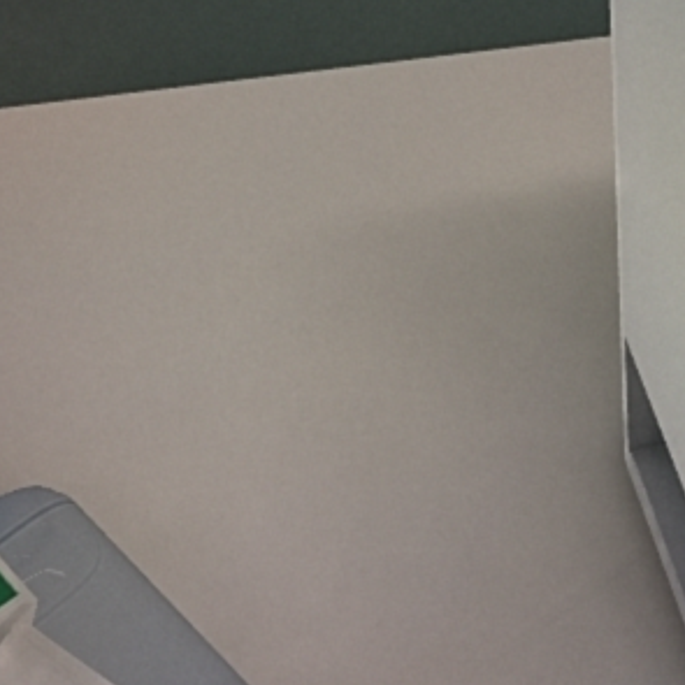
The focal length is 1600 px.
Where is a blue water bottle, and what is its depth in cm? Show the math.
Pixel: (98, 623)
Edge pixels: (95, 673), (162, 594)
Span in pixels = sqrt((162 - 95)**2 + (673 - 594)**2) = 104 px
True span ~ 3.1 cm
Distance from the camera = focal length * true span / span in pixels = 1600 * 3.1 / 104 = 47.7 cm
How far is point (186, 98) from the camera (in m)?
0.692
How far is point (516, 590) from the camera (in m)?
0.552
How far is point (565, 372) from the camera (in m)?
0.609
